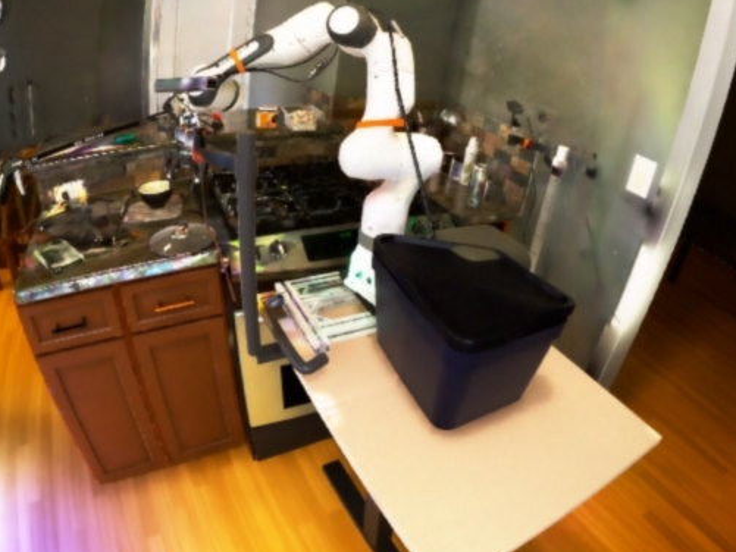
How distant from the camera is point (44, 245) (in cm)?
110.5

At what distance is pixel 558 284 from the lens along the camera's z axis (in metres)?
1.55

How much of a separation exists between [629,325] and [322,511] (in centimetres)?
124.6

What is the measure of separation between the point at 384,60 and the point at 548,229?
2.988 ft

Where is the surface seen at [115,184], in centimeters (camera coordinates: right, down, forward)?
(-93.4, -33.9, 149.8)

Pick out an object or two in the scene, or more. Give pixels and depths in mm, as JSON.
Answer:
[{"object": "cupboard door", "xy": [197, 417], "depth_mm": 1416}, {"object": "grate", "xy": [275, 181], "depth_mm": 1550}, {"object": "glass pan lid", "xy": [177, 235], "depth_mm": 1162}, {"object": "counter drawer", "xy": [156, 301], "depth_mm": 1166}, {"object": "storage tub", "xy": [459, 389], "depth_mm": 753}, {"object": "black lid", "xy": [459, 316], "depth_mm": 762}]

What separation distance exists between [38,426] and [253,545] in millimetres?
1146

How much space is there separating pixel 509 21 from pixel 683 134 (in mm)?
850

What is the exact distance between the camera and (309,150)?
1.82 meters

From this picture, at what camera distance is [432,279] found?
853 millimetres

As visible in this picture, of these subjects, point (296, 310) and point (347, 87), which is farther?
point (347, 87)

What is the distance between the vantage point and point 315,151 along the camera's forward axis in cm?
183.7

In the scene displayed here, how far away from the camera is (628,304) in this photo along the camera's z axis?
4.176 feet

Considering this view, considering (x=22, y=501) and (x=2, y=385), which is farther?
(x=2, y=385)

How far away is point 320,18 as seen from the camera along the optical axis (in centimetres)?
99.1

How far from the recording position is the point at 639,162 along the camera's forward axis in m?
1.16

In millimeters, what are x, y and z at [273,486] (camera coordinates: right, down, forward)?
(-371, 768, 1561)

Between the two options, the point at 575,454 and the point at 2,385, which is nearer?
the point at 575,454
